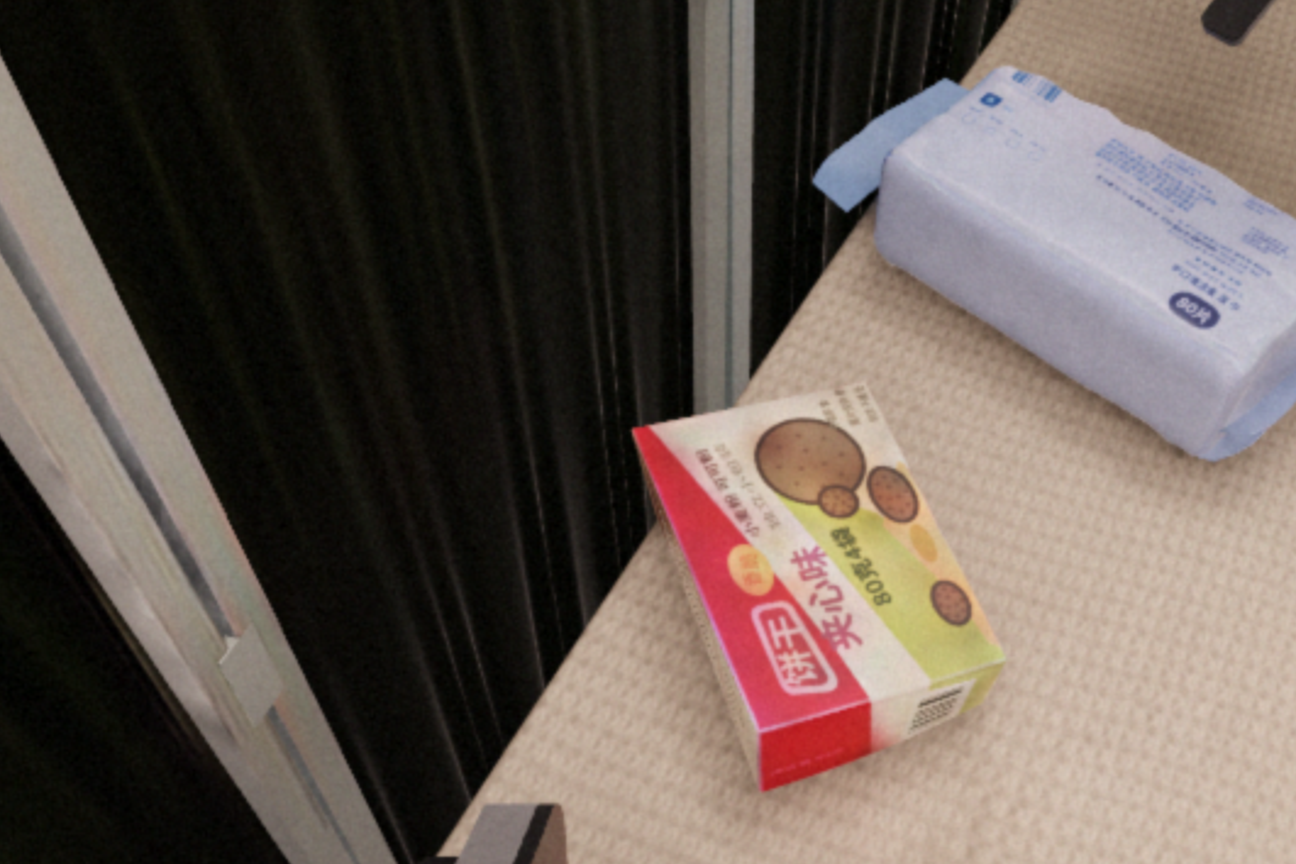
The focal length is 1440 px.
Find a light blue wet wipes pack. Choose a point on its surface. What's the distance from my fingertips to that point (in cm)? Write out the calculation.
Where the fingertips would meet: pixel (996, 854), depth ≈ 14.8 cm
Light blue wet wipes pack: pixel (960, 203), depth ≈ 65.9 cm
Forward = object depth - fingertip depth = 65.9 - 14.8 = 51.1 cm
Right of the fingertips ≈ 3.5 cm
Down from the fingertips ≈ -18.1 cm
Total distance = √(forward² + right² + down²) = √(51.1² + 3.5² + (-18.1)²) = 54.3 cm
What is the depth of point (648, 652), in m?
0.585
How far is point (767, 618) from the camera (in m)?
0.543
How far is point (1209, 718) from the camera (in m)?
0.588
